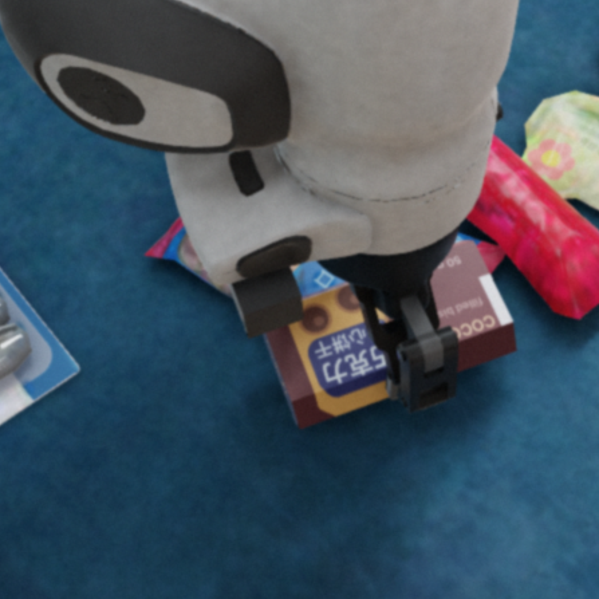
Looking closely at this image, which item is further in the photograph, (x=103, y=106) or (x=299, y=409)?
(x=299, y=409)

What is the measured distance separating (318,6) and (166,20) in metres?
0.051

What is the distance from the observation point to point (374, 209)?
425 millimetres

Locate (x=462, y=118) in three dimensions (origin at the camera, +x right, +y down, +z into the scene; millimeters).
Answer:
(56, -62, 383)

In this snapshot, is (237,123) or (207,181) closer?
(237,123)

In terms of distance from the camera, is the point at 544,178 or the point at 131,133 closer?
the point at 131,133

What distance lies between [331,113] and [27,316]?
0.376 meters

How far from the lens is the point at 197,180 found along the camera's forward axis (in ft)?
1.479

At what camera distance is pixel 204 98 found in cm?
36.4

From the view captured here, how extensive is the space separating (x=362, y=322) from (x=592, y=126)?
217mm

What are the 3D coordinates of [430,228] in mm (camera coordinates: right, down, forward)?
(52, -28, 447)

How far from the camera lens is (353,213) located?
427mm

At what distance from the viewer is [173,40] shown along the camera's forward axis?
351mm

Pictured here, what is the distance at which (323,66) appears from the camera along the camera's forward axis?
1.156 feet

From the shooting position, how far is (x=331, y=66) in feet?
1.150

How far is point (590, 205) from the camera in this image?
0.702 metres

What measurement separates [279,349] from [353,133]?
0.833ft
